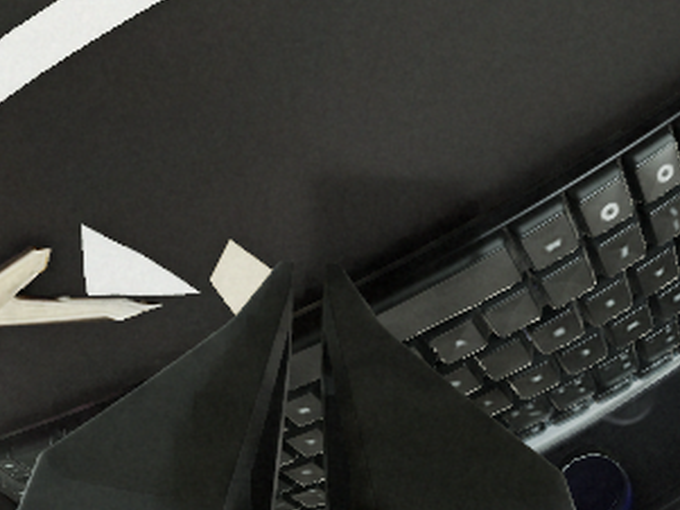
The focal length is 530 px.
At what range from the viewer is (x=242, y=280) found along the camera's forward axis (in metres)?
0.157

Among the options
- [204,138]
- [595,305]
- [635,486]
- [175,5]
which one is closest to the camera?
[175,5]

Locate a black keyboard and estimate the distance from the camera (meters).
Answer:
(654,289), 0.151 meters

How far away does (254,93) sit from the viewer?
0.123m

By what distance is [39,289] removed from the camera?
15.9 centimetres

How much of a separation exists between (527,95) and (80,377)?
0.184 m

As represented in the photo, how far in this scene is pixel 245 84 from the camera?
0.398 feet

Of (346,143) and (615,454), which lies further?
(615,454)

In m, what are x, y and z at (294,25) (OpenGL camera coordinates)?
(-0.010, 0.052, -0.113)

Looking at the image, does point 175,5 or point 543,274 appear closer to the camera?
point 175,5

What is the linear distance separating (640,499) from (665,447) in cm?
2.4

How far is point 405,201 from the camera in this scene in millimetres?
145

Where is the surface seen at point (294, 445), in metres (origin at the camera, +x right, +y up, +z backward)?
(-0.016, -0.070, -0.185)

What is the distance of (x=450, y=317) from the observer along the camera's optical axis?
0.150 meters

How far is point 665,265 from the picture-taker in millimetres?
145

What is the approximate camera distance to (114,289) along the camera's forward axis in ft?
0.519

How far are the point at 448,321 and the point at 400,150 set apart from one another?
53 millimetres

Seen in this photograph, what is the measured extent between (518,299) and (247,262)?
0.259ft
